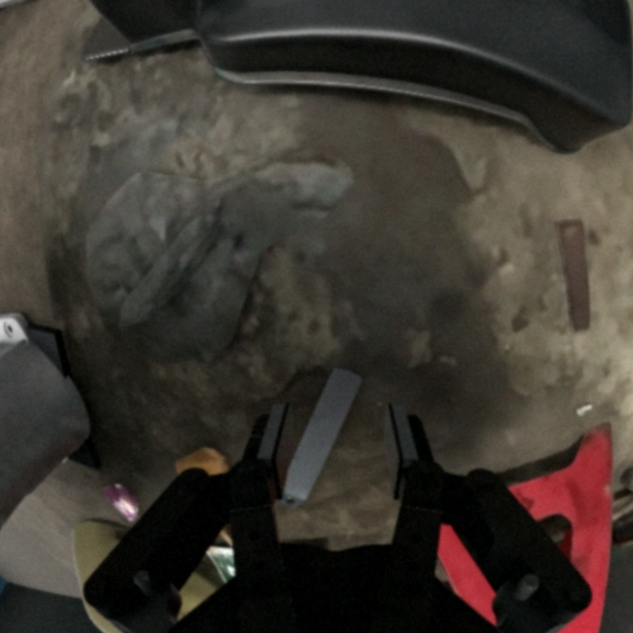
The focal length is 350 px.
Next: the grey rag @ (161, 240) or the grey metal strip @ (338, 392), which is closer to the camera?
The grey rag is nearer the lens.
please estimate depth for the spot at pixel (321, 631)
2.2 inches from the camera.
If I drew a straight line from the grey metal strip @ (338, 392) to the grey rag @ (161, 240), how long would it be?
Around 6.2 inches, point to point.
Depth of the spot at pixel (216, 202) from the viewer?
The spot at pixel (216, 202) sits about 7.7 inches away.
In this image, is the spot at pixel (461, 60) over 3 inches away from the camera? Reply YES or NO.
YES
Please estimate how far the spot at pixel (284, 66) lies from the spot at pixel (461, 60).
Somewhere around 3.2 inches.
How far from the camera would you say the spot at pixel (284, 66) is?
Somewhere near 5.7 inches.
